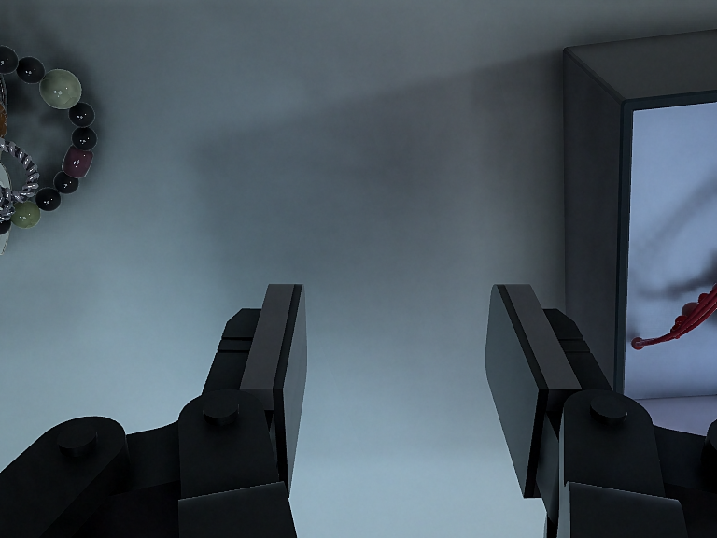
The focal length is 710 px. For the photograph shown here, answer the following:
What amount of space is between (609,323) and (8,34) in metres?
0.17

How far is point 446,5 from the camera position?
0.18 metres

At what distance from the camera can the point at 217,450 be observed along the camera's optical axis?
0.309ft

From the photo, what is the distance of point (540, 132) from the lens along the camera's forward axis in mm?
198

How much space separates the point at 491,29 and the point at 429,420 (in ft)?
0.42

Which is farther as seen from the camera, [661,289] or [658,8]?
[661,289]

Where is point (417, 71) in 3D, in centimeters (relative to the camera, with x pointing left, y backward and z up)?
(-1.6, -19.3, 5.3)

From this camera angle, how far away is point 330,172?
0.21 meters

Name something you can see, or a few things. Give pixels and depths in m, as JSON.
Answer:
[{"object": "red cord bracelet", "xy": [689, 309], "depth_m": 0.202}]

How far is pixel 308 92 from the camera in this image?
0.20 metres

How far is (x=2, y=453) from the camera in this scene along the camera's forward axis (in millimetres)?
262

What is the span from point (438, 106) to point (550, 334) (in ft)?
0.31

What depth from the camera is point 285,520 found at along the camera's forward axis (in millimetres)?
77

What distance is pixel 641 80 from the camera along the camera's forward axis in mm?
145

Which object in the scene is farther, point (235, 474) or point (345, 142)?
point (345, 142)

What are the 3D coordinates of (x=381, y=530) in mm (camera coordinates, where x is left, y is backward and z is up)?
(-9, -271, -99)

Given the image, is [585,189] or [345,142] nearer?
[585,189]

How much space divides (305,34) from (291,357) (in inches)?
4.12
